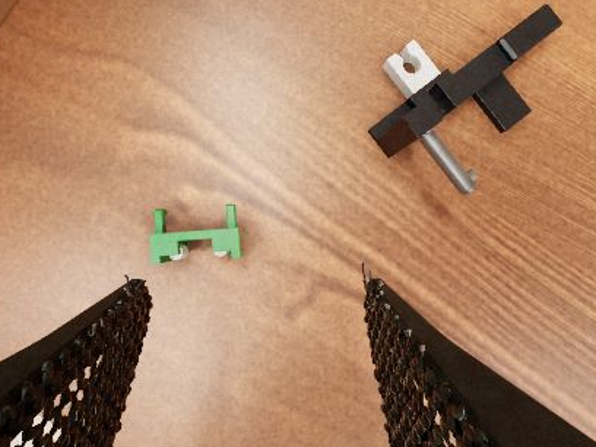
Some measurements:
What's the depth to the green bracket @ (173, 241) (centimetres)? Tell me briefly.

Roughly 19.5cm.

Please estimate how far the point at (582, 244) lies from the green bracket @ (173, 241). Use centimetres. Tell me briefly.

About 30.3cm, straight-line.

camera to the black bar mechanism @ (441, 89) distance pls
Use centimetres. Tell me briefly.

I'd say 22.8cm.

Let me check the distance from the black bar mechanism @ (441, 89) to the point at (70, 365). Use centimetres. Tell me briefly.

Just about 25.8cm.

From the camera, how far is the point at (177, 291) (centimetres)? Tell me briefly.

21.9cm, roughly.

What's the length of the vector from the point at (449, 301) to the point at (177, 291) (centimetres)? Tell me briefly.

Roughly 20.2cm.

What is the direct line distance between the point at (339, 142) and the point at (398, 143) (centimetres)? Tell me briefly.

Around 4.4cm, point to point.

